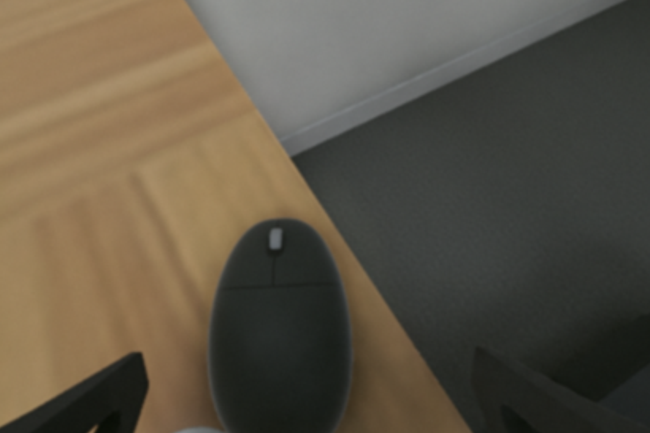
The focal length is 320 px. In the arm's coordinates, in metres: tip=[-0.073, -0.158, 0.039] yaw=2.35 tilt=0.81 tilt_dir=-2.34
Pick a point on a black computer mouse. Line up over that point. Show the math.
Black computer mouse: pixel (297, 365)
Where the gripper would land: (310, 368)
Offset right in the picture ≈ -0.006 m
Offset up in the picture ≈ 0.001 m
Picture right, in the arm's axes = (cos(yaw), sin(yaw)) = (cos(2.35), sin(2.35)) = (-0.703, 0.711)
Picture up, in the arm's axes = (-sin(yaw), cos(yaw)) = (-0.711, -0.703)
Move = offset right × picture right + offset up × picture up = -0.006 × (-0.703, 0.711) + 0.001 × (-0.711, -0.703) = (0.004, -0.005) m
Target = tip + move = (-0.073, -0.158) + (0.004, -0.005) = (-0.069, -0.163) m
Distance to move = √(0.004² + (-0.005)²) = 0.006 m
Already lined up (within 0.02 m)? 0.006 < 0.02, so yes
